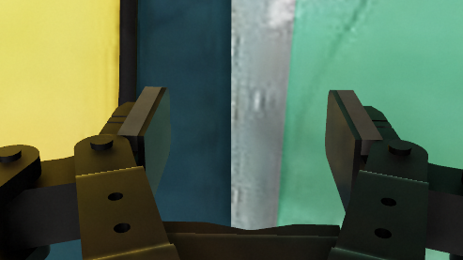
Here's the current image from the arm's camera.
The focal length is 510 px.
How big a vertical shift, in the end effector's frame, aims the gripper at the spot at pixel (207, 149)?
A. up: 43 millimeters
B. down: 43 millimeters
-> B.
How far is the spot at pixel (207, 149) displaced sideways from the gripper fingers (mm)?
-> Left: 18 millimeters
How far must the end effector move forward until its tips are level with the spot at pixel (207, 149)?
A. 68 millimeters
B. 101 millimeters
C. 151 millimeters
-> A.
